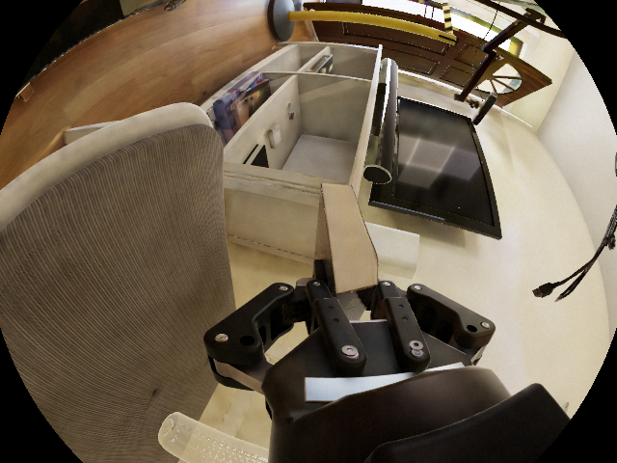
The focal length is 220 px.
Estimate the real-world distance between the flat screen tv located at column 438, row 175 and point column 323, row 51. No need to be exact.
33 in.
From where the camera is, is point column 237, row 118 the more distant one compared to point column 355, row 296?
Yes.
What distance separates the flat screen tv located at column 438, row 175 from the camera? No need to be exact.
29 in.
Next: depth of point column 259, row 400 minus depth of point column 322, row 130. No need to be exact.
-16 in.
